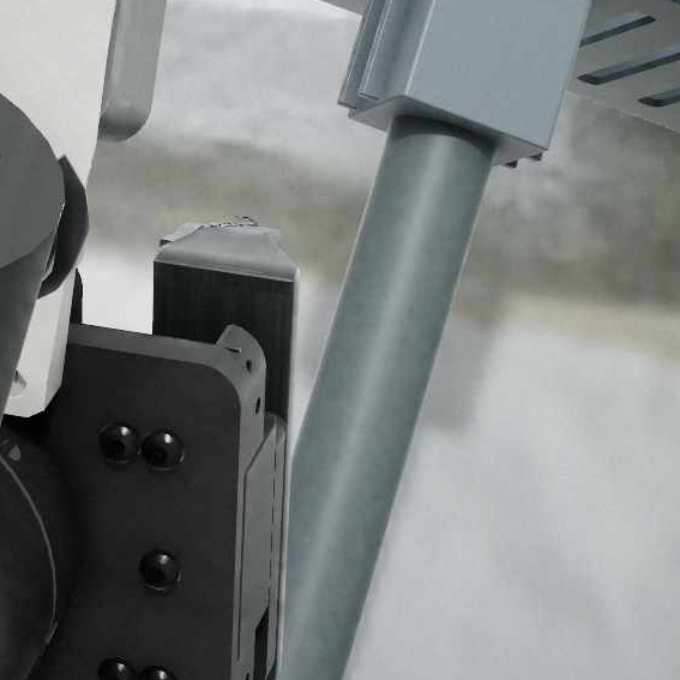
What depth does the camera see the surface at [481, 401] at? I need it in inches. Answer: 27.3
Work out how far the surface at [272, 214] is from the camera's viewpoint. I need it in inches. Answer: 28.4
Depth to the surface at [71, 542], please. I need it in inches. Answer: 15.2
Which object, the surface at [215, 102] or the surface at [61, 32], has more distance to the camera? Answer: surface at [215, 102]
distance from camera to the surface at [405, 589]? I need it in inches. Answer: 26.4
Tell me the distance between the camera and the surface at [581, 234]. I need it in inches. Answer: 28.2
